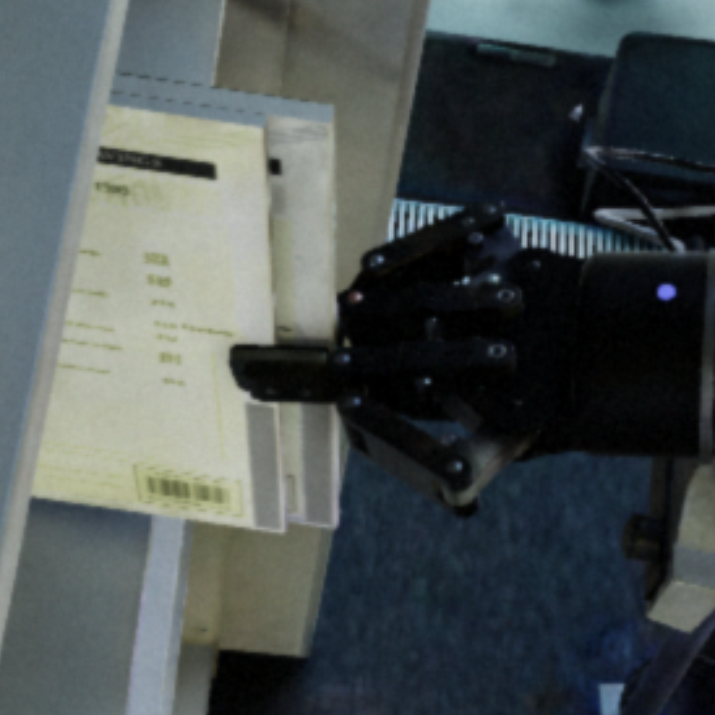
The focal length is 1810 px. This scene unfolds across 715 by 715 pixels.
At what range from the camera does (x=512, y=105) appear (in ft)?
8.609

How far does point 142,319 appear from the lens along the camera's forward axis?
2.196ft

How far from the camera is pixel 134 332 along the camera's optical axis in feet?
2.220

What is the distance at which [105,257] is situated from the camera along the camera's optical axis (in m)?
0.644

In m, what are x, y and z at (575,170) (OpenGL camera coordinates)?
(0.309, 0.264, -2.566)

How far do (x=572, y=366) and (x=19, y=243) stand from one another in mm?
294

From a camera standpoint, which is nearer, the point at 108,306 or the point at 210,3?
the point at 108,306

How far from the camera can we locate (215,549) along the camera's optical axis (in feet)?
5.944

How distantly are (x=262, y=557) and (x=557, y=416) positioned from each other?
128.7 centimetres

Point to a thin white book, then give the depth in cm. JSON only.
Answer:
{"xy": [301, 309], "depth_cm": 65.8}

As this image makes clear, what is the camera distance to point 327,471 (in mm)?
741

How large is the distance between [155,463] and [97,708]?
0.102 m

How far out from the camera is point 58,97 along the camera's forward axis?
16.24 inches

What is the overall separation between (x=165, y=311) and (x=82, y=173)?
25.7cm

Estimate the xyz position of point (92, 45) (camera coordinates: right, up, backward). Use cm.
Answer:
(-6.0, 7.1, -42.3)

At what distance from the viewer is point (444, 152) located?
100.62 inches
